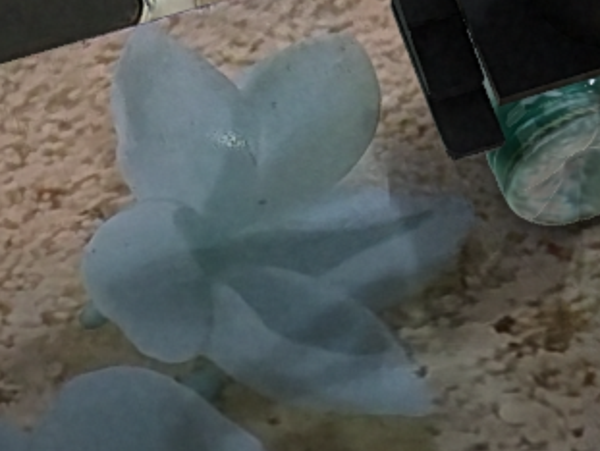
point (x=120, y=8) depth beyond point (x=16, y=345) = 443 mm
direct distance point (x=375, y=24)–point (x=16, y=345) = 206 mm
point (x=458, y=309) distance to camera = 738 mm
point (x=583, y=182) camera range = 738 mm
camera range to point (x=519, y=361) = 725 mm
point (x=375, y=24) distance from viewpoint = 813 mm
